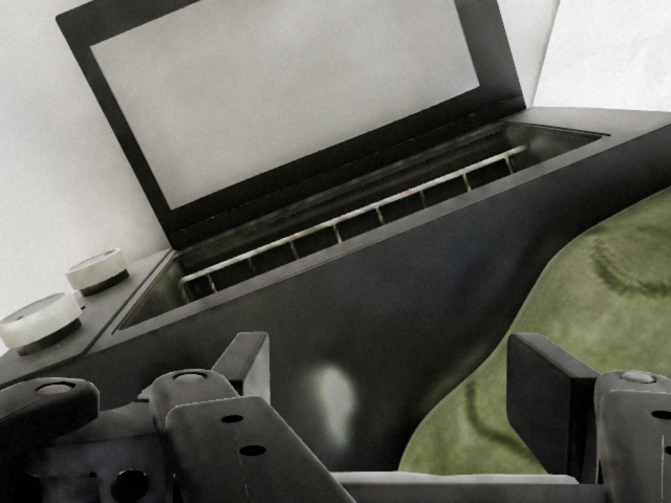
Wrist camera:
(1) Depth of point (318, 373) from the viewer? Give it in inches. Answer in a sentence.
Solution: The depth is 9.9 inches.
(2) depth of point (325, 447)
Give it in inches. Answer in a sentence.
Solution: Its depth is about 10.2 inches.
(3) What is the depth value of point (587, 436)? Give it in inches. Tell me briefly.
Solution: Estimated at 3.8 inches.
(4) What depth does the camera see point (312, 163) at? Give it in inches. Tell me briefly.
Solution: About 16.2 inches from the camera.
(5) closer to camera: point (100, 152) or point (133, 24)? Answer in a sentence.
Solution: It looks like point (133, 24) is nearer.
